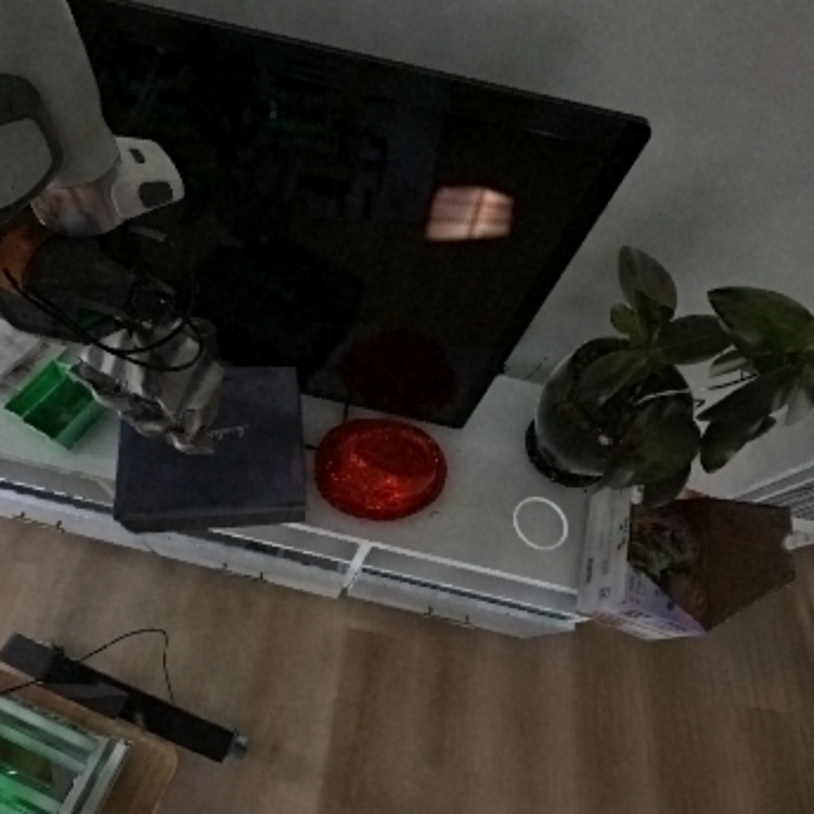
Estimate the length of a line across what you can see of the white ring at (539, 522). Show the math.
Real span ≈ 10.8 cm
Edge pixels: (520, 503), (561, 544)
Span in the image = √((561 − 520)² + (544 − 503)²) = 58 px
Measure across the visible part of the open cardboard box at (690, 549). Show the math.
Real span ≈ 25.3 cm
Edge pixels: (679, 636), (698, 492)
Span in the image = √((698 − 679)² + (636 − 492)²) = 145 px
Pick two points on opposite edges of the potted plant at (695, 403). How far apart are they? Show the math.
Real span ≈ 29.0 cm
Edge pixels: (677, 494), (718, 288)
Span in the image = √((718 − 677)² + (494 − 288)²) = 210 px
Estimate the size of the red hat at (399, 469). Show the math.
Real span ≈ 26.5 cm
Edge pixels: (314, 469), (446, 469)
Span in the image = 446 − 314 = 132 px
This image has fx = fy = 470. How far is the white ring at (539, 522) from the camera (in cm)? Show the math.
Distance = focal length × real span ÷ span in the image = 470 × 10.8 ÷ 58 = 87.5 cm
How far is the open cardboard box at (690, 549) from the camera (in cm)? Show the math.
Distance = focal length × real span ÷ span in the image = 470 × 25.3 ÷ 145 = 82.0 cm
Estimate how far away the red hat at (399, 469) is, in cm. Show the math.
Distance = focal length × real span ÷ span in the image = 470 × 26.5 ÷ 132 = 94.4 cm
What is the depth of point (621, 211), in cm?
76.9
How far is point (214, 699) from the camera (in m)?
1.284
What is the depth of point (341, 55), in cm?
45.1
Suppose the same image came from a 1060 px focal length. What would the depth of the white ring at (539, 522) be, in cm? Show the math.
Distance = focal length × real span ÷ span in the image = 1060 × 10.8 ÷ 58 = 197.4 cm
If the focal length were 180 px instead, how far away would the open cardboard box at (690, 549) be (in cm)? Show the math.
Distance = focal length × real span ÷ span in the image = 180 × 25.3 ÷ 145 = 31.4 cm
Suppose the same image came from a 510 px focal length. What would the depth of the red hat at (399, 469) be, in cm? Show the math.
Distance = focal length × real span ÷ span in the image = 510 × 26.5 ÷ 132 = 102.4 cm
